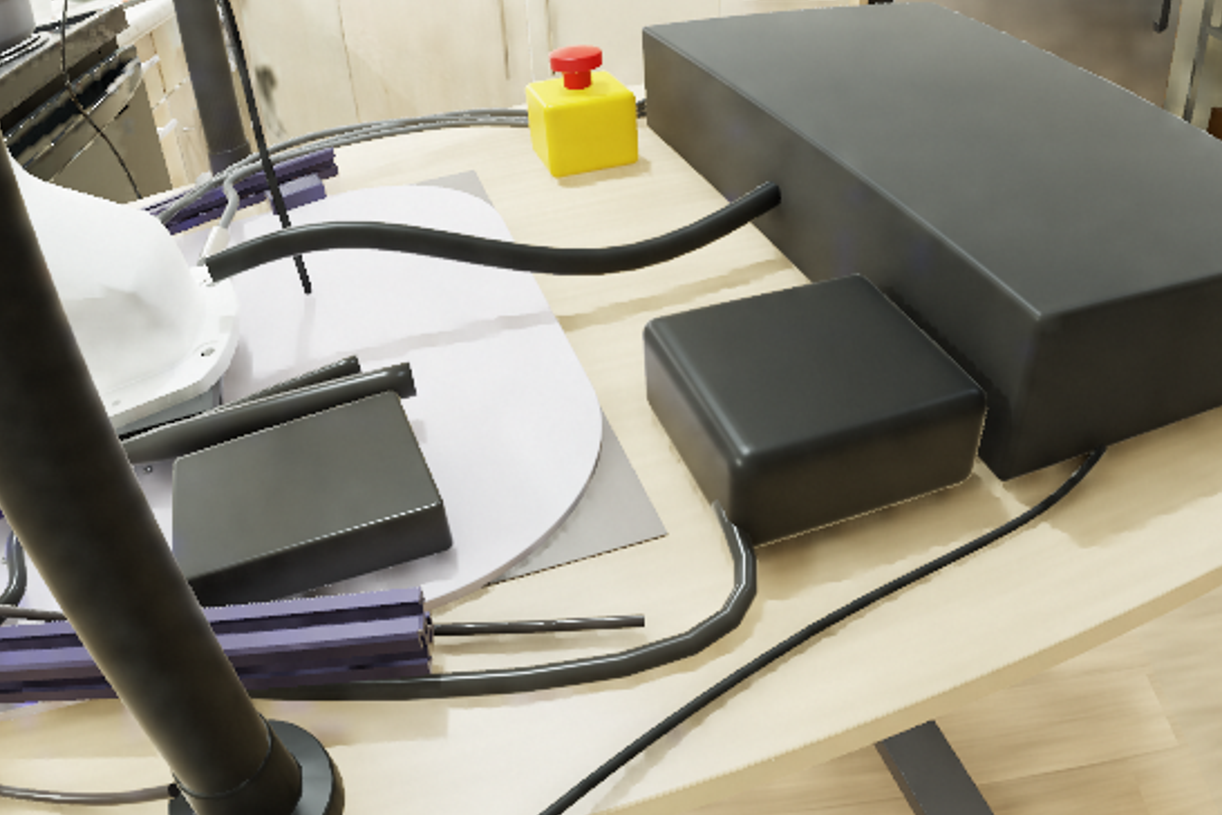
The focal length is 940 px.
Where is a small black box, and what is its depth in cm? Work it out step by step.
Location: (858, 377)
Opposite edges: (671, 443), (950, 357)
Size in pixels = sqrt((950 - 671)^2 + (443 - 357)^2) = 292 px
True size: about 12.9 cm
Depth = focal length * true size / size in pixels = 940 * 12.9 / 292 = 41.5 cm
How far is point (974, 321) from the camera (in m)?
0.388
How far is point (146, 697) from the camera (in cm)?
23.1
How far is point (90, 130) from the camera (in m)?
0.871
